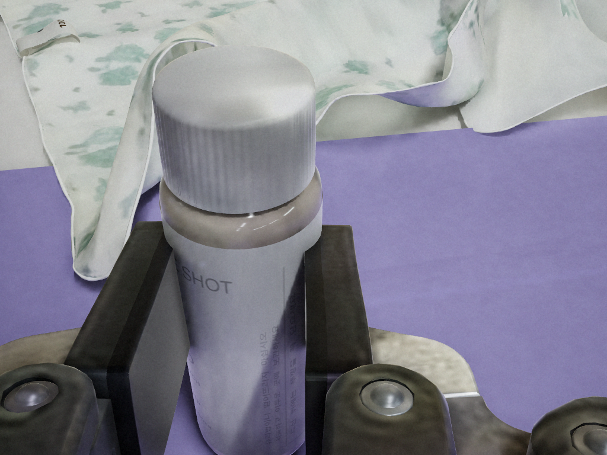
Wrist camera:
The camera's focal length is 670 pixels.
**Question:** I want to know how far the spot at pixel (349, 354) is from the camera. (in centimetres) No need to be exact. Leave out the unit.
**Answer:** 7

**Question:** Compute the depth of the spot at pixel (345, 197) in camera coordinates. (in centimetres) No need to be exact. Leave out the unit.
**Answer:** 19

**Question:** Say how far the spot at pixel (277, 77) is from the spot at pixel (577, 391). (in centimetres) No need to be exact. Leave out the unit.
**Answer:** 10

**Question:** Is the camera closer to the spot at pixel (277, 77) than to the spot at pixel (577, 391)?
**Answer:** yes

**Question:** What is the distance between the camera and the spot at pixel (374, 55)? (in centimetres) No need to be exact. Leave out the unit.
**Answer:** 25

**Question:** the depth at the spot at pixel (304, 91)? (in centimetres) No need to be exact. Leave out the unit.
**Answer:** 8

